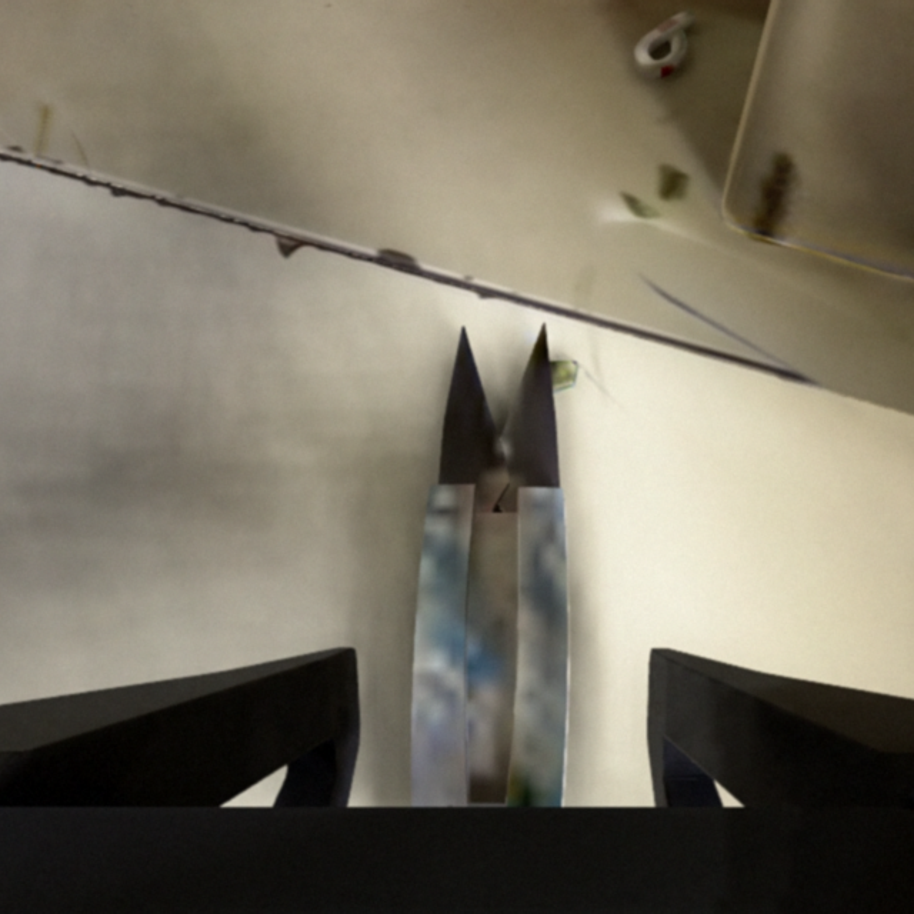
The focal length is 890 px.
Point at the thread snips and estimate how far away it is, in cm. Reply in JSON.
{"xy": [477, 677], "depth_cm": 13.7}
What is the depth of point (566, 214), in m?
0.206
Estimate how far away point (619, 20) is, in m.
0.249
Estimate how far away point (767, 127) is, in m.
0.180
